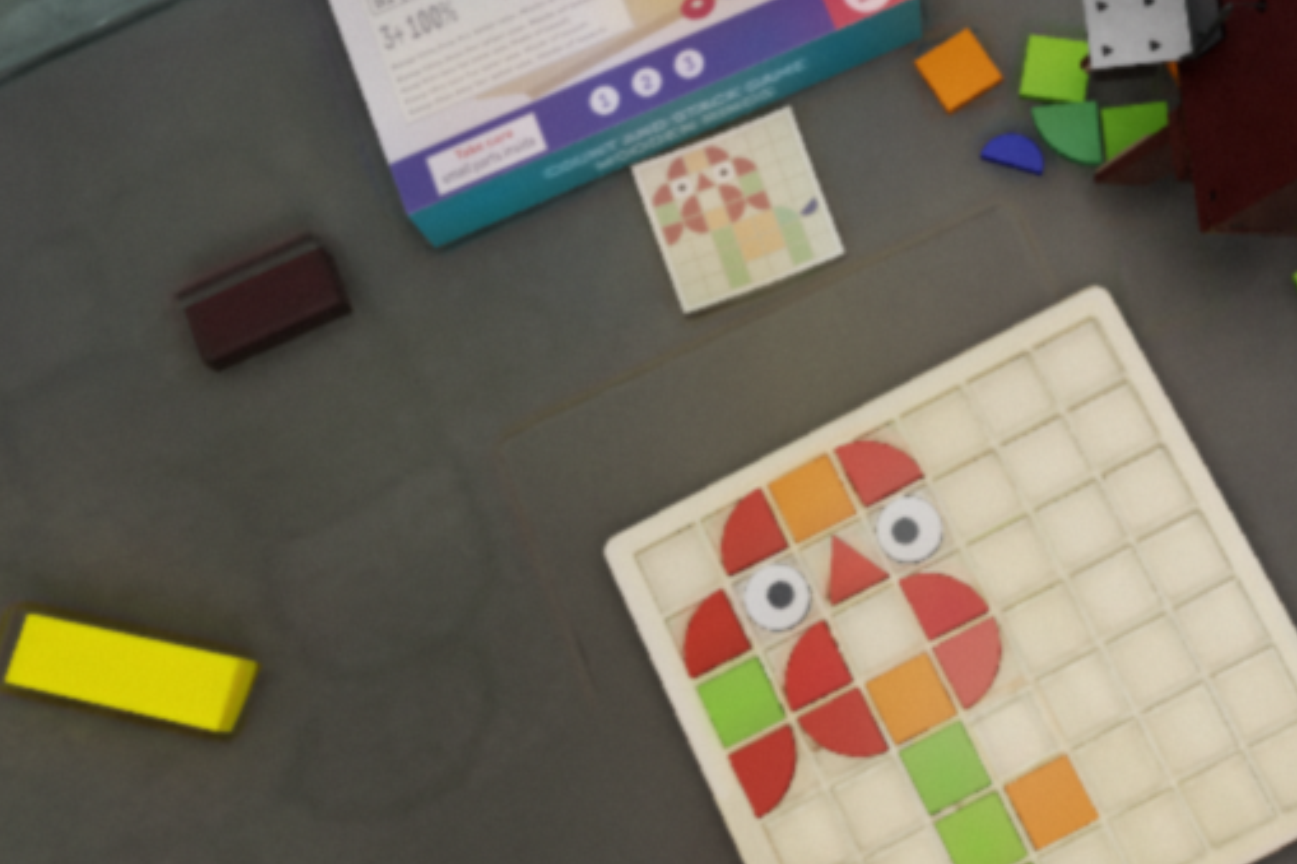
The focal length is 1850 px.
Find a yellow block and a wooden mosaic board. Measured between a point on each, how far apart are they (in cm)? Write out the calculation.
Yellow block: at (143, 666), depth ≈ 72.1 cm
Wooden mosaic board: at (1107, 618), depth ≈ 69.8 cm
Gap in the image plane ≈ 37.2 cm
Depth gap = 72.1 - 69.8 = 2.3 cm
Distance = √(gap in the image plane² + depth gap²) = √(37.2² + 2.3²) = 37.3 cm
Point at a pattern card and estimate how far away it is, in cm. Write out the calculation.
Location: (732, 212)
Edges: (657, 240), (817, 180)
Size in the image = √((817 - 657)² + (240 - 180)²) = 171 px
True size ≈ 6.9 cm
Distance from the camera = focal length · true size / size in the image = 1850 · 6.9 / 171 = 74.6 cm
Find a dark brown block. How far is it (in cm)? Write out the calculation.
Location: (301, 304)
Edges: (196, 342), (340, 277)
Size in the image = √((340 - 196)² + (342 - 277)²) = 158 px
True size ≈ 6.4 cm
Distance from the camera = focal length · true size / size in the image = 1850 · 6.4 / 158 = 74.9 cm
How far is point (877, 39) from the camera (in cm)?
74.1
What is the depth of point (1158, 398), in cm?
70.8
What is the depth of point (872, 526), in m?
0.714
